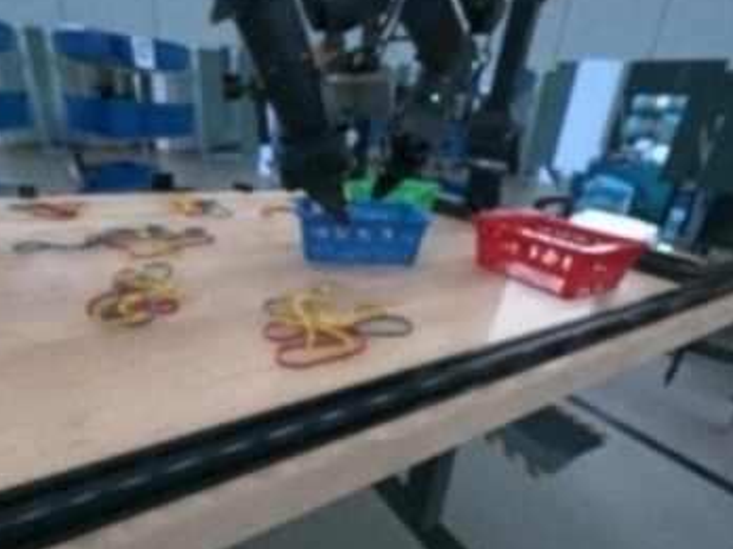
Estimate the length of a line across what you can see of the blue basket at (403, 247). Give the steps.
Physical size ≈ 13.8 cm
Edge pixels: (299, 228), (423, 236)
Size in the image = √((423 - 299)² + (236 - 228)²) = 124 px
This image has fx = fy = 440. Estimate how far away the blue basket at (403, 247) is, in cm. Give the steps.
Distance = focal length × physical size / size in the image = 440 × 13.8 / 124 = 49.0 cm
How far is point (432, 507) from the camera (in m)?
1.062
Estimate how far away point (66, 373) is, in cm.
27.3
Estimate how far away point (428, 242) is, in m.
0.631
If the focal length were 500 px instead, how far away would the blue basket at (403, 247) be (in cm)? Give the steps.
Distance = focal length × physical size / size in the image = 500 × 13.8 / 124 = 55.6 cm
